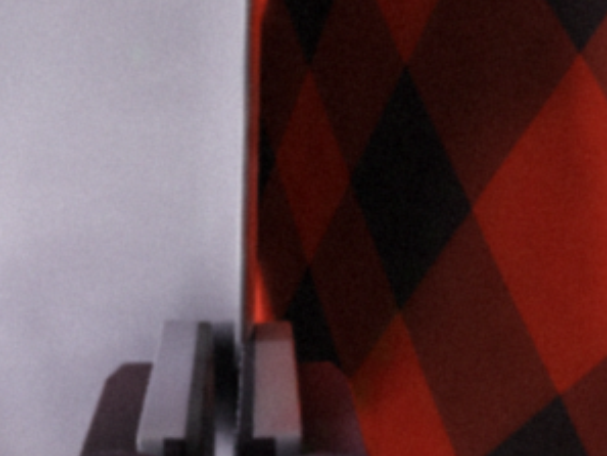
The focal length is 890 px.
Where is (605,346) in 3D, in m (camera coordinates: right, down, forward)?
(0.046, 0.018, 0.139)

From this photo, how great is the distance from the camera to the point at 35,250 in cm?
12.6

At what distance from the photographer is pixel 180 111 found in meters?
0.121

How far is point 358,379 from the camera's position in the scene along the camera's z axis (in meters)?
0.230

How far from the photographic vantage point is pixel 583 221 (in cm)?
14.2

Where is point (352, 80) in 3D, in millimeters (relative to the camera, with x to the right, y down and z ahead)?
(12, -36, 222)

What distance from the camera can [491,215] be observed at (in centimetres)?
16.7

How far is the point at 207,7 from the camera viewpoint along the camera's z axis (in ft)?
0.405

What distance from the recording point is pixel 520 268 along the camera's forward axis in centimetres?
15.9

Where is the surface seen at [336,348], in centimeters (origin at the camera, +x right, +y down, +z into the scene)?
(0.9, 3.3, 24.3)

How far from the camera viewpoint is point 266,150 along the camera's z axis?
28.9 cm

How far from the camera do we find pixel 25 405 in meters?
0.134
